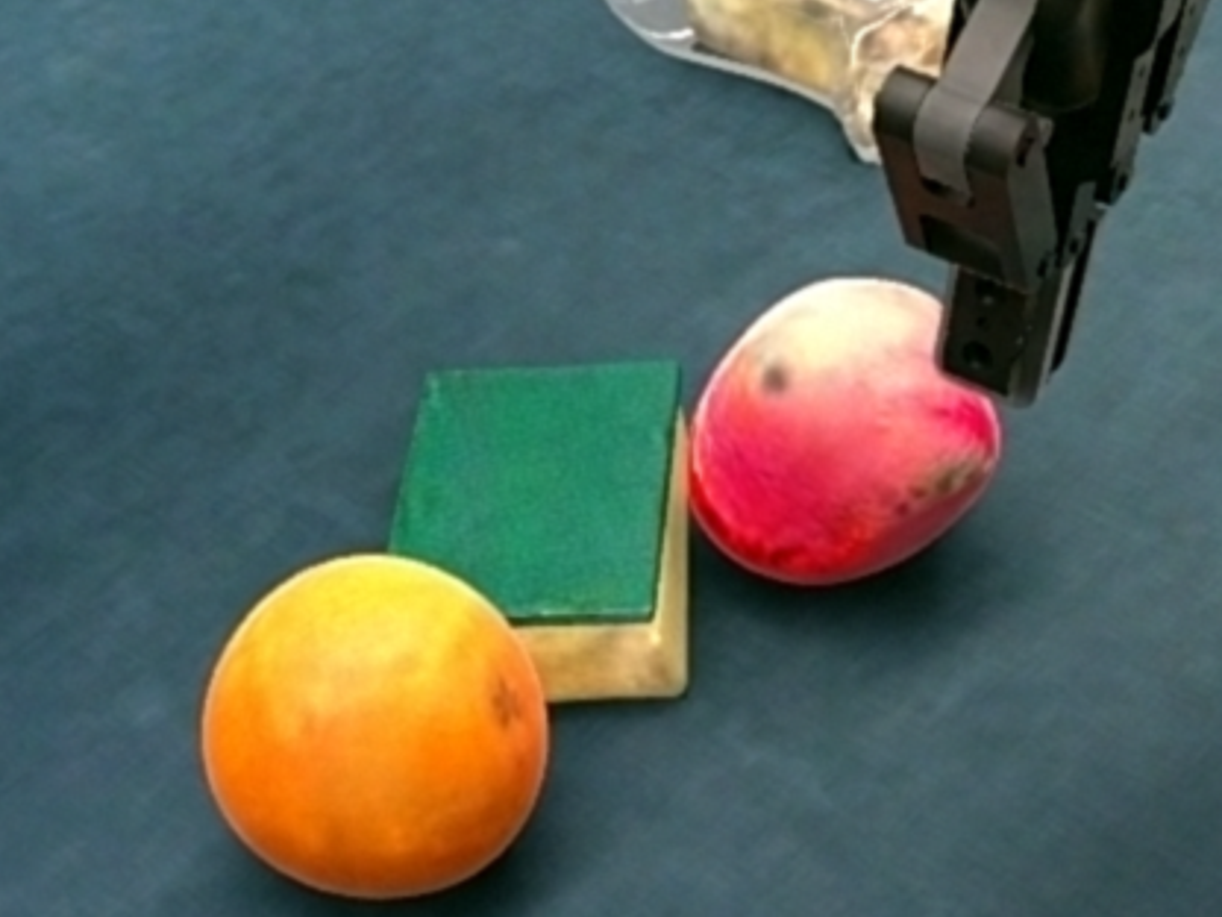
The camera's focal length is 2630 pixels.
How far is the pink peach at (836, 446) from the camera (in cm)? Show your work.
True span ~ 7.0 cm
Opposite edges: (769, 312), (895, 563)
Span in pixels = sqrt((895 - 769)**2 + (563 - 312)**2) = 281 px
Depth = focal length * true span / span in pixels = 2630 * 7.0 / 281 = 65.5 cm
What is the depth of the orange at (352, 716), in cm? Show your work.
True span ~ 7.5 cm
Opposite edges: (223, 652), (531, 806)
Span in pixels = sqrt((531 - 223)**2 + (806 - 652)**2) = 344 px
Depth = focal length * true span / span in pixels = 2630 * 7.5 / 344 = 57.3 cm
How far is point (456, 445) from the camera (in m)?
0.680
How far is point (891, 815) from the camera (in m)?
0.604
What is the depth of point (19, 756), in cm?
64.2
